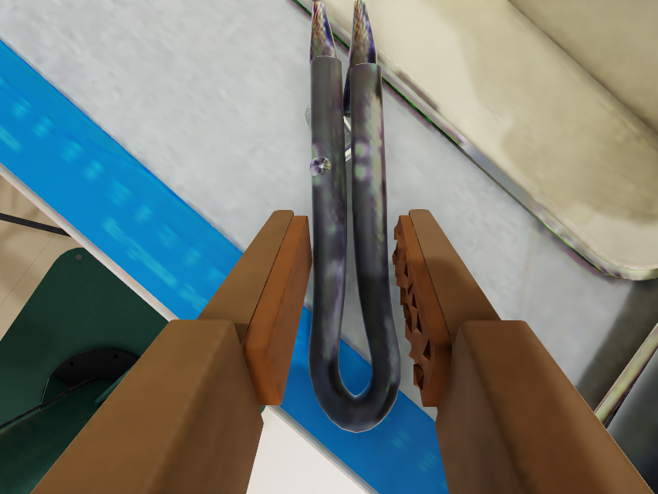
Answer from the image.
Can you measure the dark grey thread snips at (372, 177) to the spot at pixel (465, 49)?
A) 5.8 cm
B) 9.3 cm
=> A)
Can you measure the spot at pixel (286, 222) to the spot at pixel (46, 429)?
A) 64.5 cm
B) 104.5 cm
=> A)
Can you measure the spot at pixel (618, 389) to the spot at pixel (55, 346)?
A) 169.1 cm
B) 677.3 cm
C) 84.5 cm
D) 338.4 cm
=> C)
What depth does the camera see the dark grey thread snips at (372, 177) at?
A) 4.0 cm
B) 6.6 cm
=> B)
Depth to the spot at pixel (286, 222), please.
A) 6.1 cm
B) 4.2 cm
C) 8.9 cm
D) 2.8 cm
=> A)
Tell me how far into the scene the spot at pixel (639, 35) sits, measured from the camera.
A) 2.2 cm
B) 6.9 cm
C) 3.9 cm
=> B)
